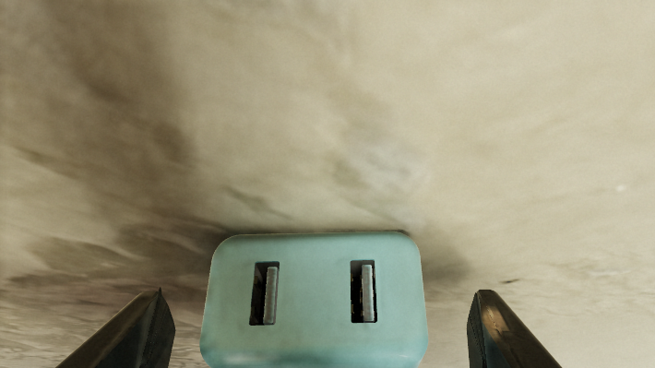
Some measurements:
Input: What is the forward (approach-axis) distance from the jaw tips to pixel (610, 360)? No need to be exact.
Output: 5cm
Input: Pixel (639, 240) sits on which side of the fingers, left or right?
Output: right
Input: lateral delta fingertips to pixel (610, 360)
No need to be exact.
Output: right by 12cm
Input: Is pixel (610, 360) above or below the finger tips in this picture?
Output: below
